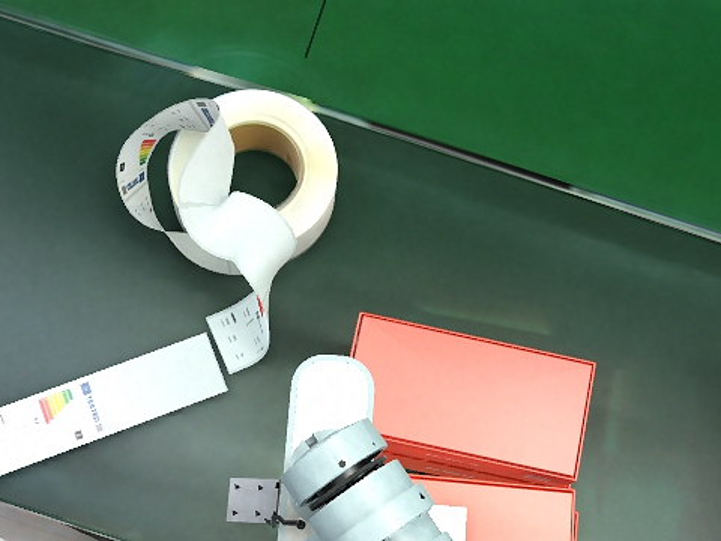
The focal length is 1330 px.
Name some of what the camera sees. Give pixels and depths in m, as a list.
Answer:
- white label roll [247,125]: 1.094 m
- white label strip [167,370]: 1.085 m

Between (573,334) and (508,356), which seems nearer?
(508,356)

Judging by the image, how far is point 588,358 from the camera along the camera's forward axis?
43.89 inches

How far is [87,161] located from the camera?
3.732 ft

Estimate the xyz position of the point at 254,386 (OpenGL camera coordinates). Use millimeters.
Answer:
(-87, -95, -1091)

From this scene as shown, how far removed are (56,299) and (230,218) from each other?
0.187 metres

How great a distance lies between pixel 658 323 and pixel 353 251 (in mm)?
265

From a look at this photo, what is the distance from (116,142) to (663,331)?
19.43 inches

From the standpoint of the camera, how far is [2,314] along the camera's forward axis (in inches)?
43.14

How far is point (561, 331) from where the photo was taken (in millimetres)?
1120

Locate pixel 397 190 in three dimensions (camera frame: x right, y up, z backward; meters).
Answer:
(0.032, 0.069, -1.147)

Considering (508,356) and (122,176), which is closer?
(508,356)

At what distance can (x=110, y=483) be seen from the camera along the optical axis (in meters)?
1.062

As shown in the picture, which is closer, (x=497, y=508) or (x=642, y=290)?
(x=497, y=508)

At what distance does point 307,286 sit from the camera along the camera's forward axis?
1.118 meters

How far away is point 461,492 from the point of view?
3.176 feet

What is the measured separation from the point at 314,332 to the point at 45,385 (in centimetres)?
22.3

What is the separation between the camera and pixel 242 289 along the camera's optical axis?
1.114 m
